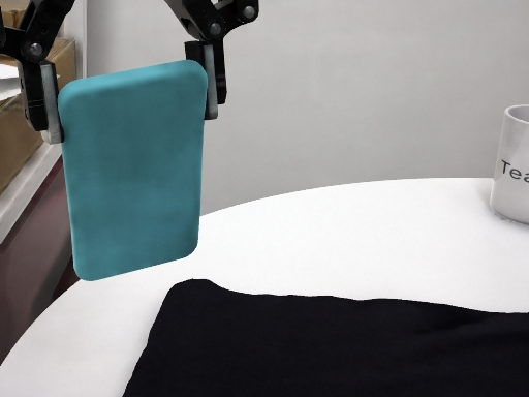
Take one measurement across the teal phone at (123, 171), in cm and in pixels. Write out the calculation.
Physical size ~ 7.1 cm
Endpoints: (65, 178), (202, 163)
Size in the image = sqrt((202 - 65)**2 + (178 - 163)**2) = 138 px
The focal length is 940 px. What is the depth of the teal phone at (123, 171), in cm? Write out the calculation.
Distance from the camera = focal length * physical size / size in the image = 940 * 7.1 / 138 = 48.4 cm
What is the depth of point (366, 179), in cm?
125.1
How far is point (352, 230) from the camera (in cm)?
83.0
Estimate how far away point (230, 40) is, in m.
1.187
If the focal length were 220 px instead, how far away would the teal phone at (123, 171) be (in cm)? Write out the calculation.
Distance from the camera = focal length * physical size / size in the image = 220 * 7.1 / 138 = 11.3 cm
